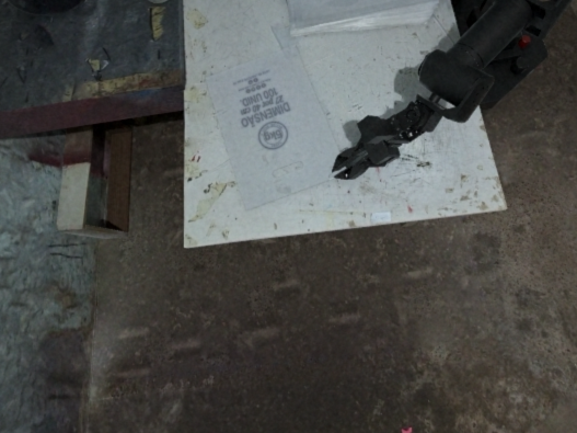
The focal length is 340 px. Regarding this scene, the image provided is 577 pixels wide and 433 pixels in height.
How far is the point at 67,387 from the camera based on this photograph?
5.022 feet

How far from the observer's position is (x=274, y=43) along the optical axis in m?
0.94

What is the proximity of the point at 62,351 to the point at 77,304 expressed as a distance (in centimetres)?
17.8

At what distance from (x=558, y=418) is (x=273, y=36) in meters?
1.73

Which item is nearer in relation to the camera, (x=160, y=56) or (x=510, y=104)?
(x=160, y=56)

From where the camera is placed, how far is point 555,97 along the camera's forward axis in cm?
150.4

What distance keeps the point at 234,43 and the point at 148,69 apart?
0.25 meters

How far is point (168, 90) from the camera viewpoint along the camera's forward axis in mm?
951

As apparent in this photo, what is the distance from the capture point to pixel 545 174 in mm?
1468

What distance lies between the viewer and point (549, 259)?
4.674 feet

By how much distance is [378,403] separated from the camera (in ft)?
4.80

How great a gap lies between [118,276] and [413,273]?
1.33 metres

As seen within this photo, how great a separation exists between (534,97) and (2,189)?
2255 mm

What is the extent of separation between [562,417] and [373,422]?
2.359 ft

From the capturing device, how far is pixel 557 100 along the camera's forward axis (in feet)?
4.92

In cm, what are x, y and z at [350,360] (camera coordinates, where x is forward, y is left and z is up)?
(150.1, -27.7, -55.7)

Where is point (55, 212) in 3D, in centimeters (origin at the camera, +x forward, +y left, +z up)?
(149.2, 92.3, 5.4)

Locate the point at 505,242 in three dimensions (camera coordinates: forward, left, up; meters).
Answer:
(1.460, -0.967, -0.088)

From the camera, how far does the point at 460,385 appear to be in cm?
142.4
